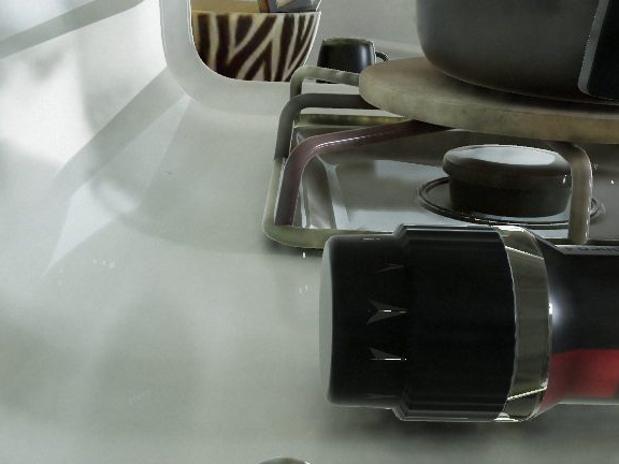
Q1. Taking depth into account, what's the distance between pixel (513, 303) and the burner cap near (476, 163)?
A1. 22.8 cm.

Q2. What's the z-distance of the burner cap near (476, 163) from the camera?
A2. 40.2 cm.

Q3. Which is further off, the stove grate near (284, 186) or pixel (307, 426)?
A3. The stove grate near (284, 186).

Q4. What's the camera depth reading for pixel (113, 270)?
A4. 28.0 cm.

